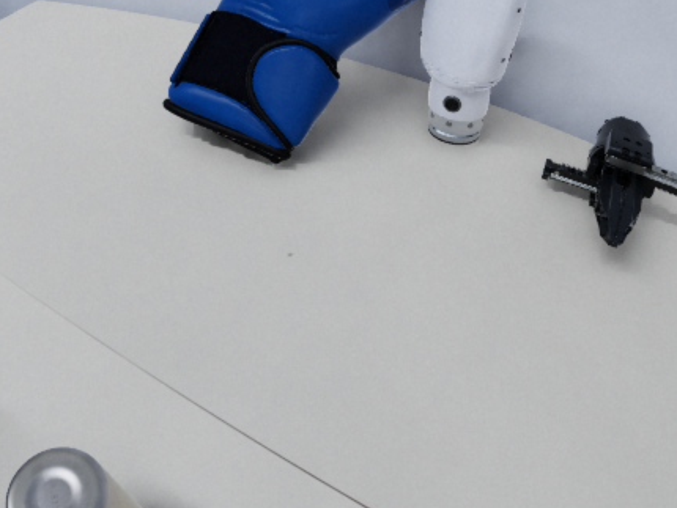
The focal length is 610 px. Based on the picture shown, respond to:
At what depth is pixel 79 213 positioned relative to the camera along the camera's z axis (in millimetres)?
456

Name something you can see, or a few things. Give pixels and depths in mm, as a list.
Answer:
- white robot hand model (473, 32): 445 mm

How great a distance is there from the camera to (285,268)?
0.410 meters

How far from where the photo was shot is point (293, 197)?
464mm

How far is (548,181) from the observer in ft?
1.594

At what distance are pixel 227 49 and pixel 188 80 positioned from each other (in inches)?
1.83

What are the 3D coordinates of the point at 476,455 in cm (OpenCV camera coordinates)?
(7.6, 10.8, 31.2)

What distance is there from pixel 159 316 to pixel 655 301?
1.130ft

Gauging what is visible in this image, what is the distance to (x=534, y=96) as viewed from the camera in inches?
21.75

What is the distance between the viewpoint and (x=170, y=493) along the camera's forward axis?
0.962 feet

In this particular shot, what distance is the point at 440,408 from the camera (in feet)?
1.093

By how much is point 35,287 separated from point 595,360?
38.8cm

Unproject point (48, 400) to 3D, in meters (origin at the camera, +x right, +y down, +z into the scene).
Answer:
(-0.178, 0.085, 0.333)

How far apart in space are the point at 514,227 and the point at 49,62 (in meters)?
0.576

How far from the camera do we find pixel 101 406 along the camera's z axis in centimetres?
33.1

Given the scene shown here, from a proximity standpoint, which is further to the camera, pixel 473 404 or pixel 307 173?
pixel 307 173
